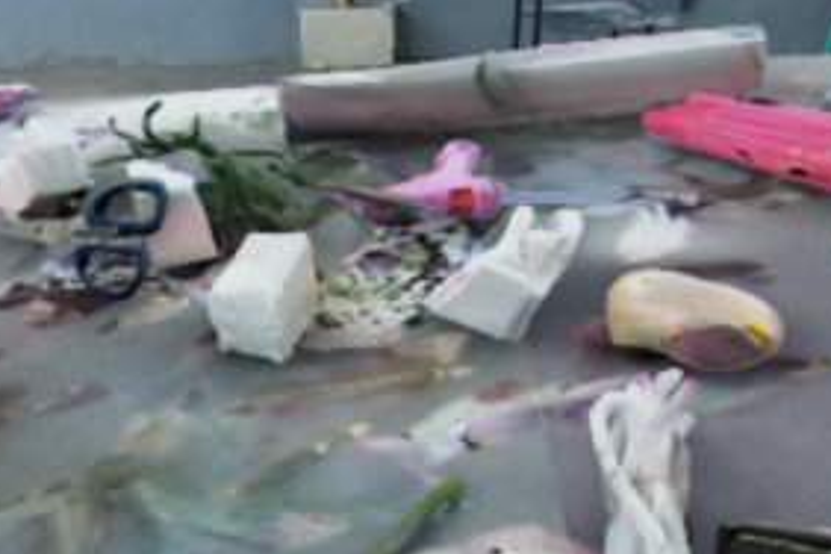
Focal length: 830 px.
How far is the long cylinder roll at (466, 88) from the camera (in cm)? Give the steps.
True span ≈ 41.1 cm
Endpoints: (277, 110), (765, 54)
Apparent span = √((765 - 277)² + (110 - 54)²) = 491 px
Distance from the camera = focal length · true span / apparent span = 830 · 41.1 / 491 = 69.5 cm
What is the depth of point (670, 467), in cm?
31.4
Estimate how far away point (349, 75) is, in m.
0.728
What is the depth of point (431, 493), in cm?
33.8
